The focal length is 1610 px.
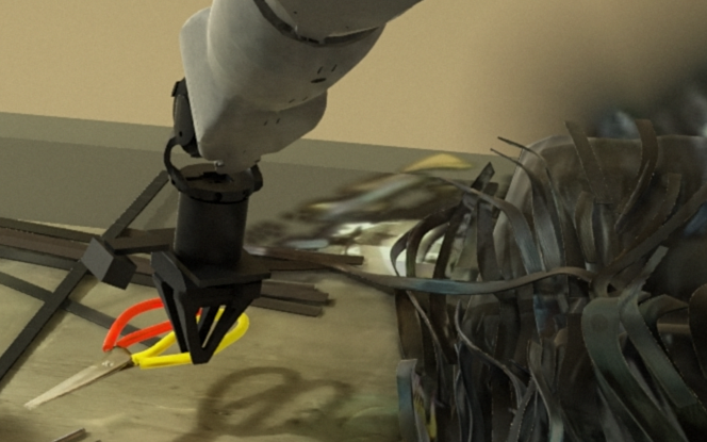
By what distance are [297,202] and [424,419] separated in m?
0.486

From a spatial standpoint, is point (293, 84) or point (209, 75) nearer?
point (293, 84)

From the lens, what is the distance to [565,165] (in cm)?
165.3

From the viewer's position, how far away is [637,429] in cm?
118.5

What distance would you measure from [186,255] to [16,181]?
58.8 centimetres

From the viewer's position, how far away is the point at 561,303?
1414 millimetres

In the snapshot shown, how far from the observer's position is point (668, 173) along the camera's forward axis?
1.572 m

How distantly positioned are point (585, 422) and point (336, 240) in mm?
556

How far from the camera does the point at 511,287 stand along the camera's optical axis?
142.2 centimetres

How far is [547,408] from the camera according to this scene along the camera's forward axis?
118.8cm

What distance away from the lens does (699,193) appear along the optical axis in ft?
4.899

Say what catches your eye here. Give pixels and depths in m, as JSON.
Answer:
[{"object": "curved strip", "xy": [464, 290], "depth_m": 1.470}, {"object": "scissors", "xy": [92, 374], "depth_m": 1.336}]

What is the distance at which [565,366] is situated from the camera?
124.9cm

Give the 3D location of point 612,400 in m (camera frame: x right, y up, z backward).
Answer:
(0.192, -0.134, -1.210)

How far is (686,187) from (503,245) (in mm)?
180

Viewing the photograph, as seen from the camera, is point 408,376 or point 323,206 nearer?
point 408,376

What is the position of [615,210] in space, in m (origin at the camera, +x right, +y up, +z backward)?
(0.242, 0.010, -1.512)

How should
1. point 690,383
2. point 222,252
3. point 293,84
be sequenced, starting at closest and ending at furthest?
1. point 293,84
2. point 690,383
3. point 222,252
